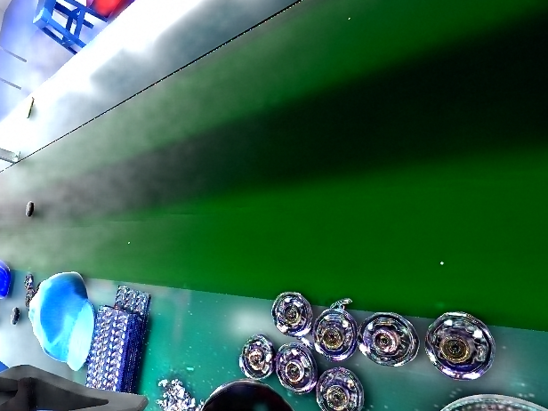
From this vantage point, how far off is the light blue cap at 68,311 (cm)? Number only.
66.5
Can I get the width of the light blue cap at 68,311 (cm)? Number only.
13.6
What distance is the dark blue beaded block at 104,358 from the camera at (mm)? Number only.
559
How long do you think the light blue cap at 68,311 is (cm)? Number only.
20.3
